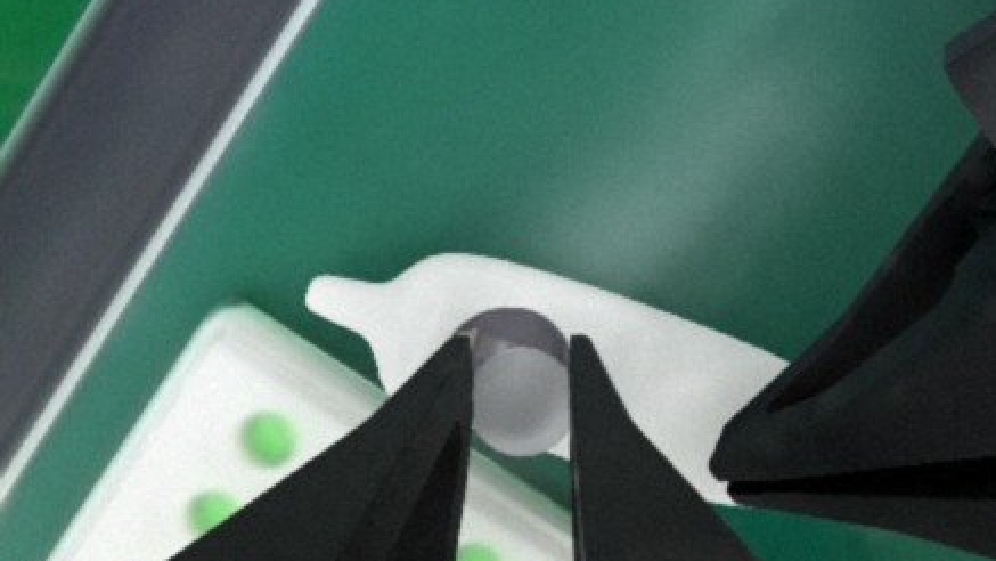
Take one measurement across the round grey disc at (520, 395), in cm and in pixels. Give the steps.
Physical size ≈ 2.0 cm
Edge pixels: (520, 348), (520, 456)
Apparent size = 456 − 348 = 108 px
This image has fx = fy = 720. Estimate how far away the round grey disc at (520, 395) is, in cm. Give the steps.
Depth = focal length × physical size / apparent size = 720 × 2.0 / 108 = 13.3 cm
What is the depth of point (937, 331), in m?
0.086
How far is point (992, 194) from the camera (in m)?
0.116
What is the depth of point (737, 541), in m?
0.068
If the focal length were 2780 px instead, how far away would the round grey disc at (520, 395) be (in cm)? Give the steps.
Depth = focal length × physical size / apparent size = 2780 × 2.0 / 108 = 51.5 cm
